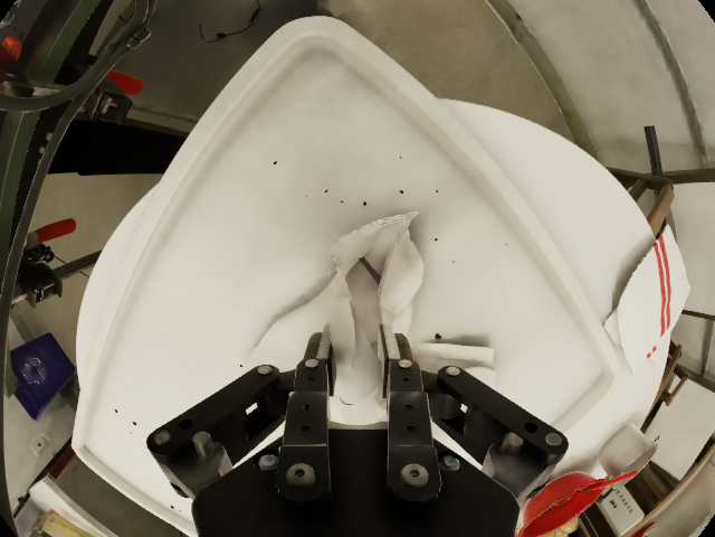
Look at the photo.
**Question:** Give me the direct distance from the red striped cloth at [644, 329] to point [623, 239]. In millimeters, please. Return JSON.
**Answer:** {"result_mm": 118}

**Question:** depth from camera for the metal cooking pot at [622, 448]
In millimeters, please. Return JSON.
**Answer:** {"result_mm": 264}

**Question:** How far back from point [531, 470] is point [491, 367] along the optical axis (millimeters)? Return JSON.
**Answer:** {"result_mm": 157}

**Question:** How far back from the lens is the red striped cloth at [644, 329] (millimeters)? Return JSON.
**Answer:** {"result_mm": 224}

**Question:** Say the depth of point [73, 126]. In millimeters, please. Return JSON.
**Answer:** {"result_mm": 199}

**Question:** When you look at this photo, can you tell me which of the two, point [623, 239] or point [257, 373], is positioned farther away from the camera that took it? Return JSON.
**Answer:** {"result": "point [623, 239]"}

